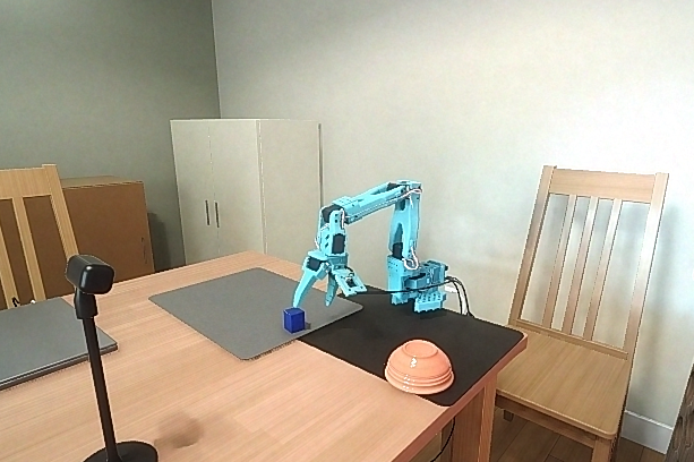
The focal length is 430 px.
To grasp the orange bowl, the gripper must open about 9.3cm.
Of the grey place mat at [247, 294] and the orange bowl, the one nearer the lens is the orange bowl.
